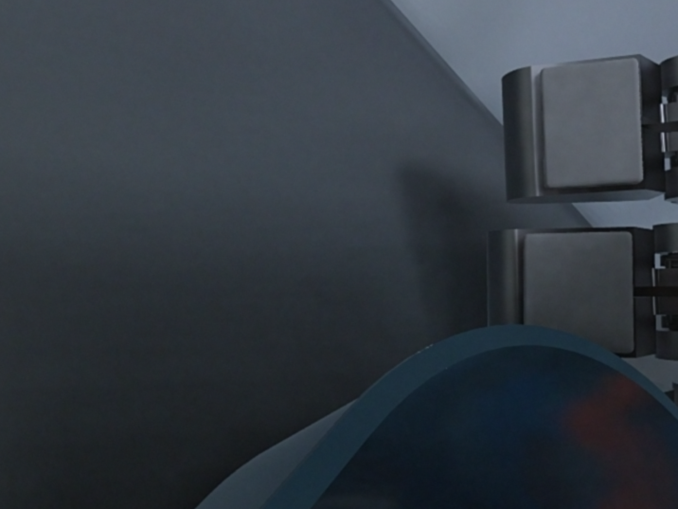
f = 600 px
Checking: how far is the spot at pixel [106, 222] from my camera right now (inches)?
=> 4.8 inches
I want to know how far the spot at pixel [364, 103] is from the camera. In inches, please.
=> 6.9 inches
Who's farther from the camera here, the spot at pixel [651, 416] or the spot at pixel [89, 284]?
=> the spot at pixel [89, 284]
depth from camera for the spot at pixel [634, 149]
In inches, please.
=> 4.7 inches
Camera-to-spot at pixel [44, 114] range (inches)?
=> 4.9 inches
